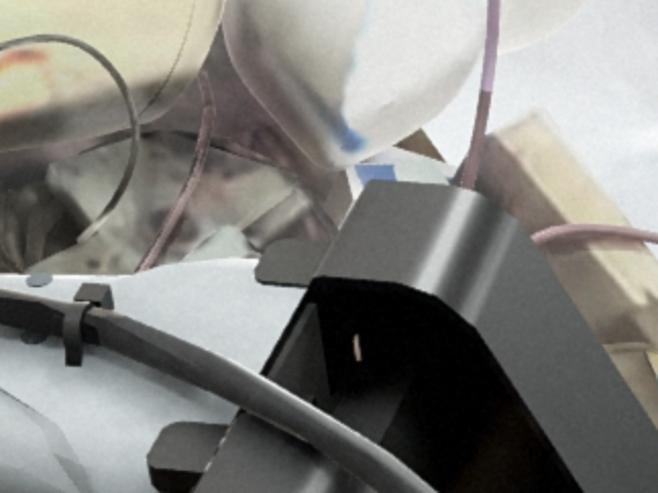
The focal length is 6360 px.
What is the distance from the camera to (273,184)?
5.275 ft

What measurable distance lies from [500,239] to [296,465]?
0.218 ft

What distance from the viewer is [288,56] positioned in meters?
1.622

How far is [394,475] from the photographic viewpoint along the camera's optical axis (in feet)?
2.891

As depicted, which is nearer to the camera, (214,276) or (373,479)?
(373,479)

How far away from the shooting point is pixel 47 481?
91.4 centimetres

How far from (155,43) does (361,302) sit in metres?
0.622

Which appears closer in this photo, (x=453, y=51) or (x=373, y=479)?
(x=373, y=479)

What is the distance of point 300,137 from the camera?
1.641 meters

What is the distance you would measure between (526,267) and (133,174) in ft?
2.158

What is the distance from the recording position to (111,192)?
1.595 meters

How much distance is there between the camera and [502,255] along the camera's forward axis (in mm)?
943

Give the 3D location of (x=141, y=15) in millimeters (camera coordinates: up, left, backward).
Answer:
(57, 46, -1554)

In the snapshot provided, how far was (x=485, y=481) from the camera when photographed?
38.09 inches

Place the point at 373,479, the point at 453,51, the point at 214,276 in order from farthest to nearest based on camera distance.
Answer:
the point at 453,51
the point at 214,276
the point at 373,479

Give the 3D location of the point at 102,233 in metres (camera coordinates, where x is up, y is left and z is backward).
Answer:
(0.003, 0.056, -1.587)
